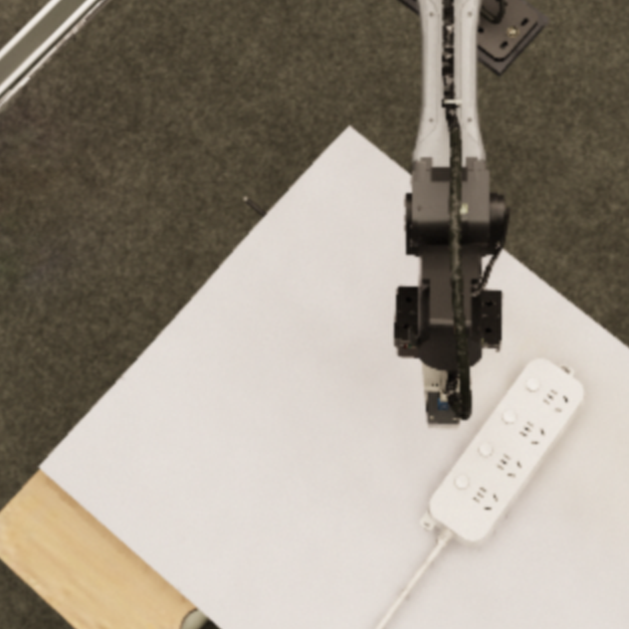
Q: Please tell me the depth of the white power strip seen at [522, 438] as seen from the camera.
A: 1.88 m
Q: Of pixel [66, 628] and pixel [444, 383], which is a longer way from the camera?
A: pixel [66, 628]
Q: If you measured straight from the white power strip seen at [522, 438] to pixel [574, 574] with a ruler, what would you get?
A: 0.15 m
